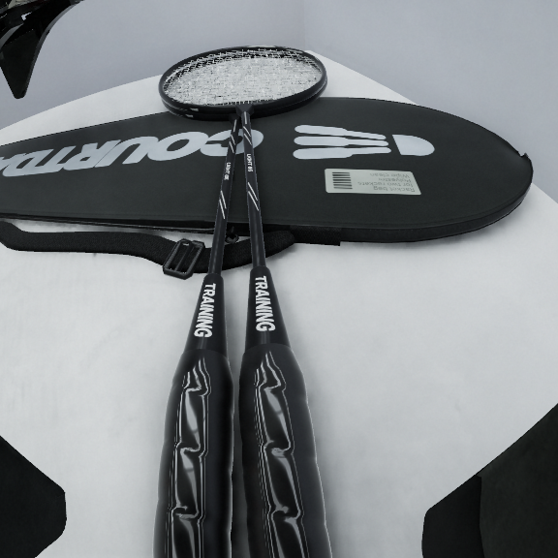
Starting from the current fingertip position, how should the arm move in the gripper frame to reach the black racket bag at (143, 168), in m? About 0.098 metres to the left, 0.167 metres up and 0.193 metres forward.
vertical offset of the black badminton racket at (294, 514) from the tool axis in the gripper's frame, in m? The up/down offset of the black badminton racket at (294, 514) from the tool axis, in the gripper's frame, is 0.018 metres down.
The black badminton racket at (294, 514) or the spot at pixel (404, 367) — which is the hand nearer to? That's the black badminton racket at (294, 514).
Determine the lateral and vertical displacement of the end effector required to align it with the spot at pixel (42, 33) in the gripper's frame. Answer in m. To center the spot at pixel (42, 33) on the tool axis, the gripper moves 0.221 metres to the left and 0.317 metres up.
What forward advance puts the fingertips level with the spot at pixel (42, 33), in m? 0.153 metres from the fingertips.
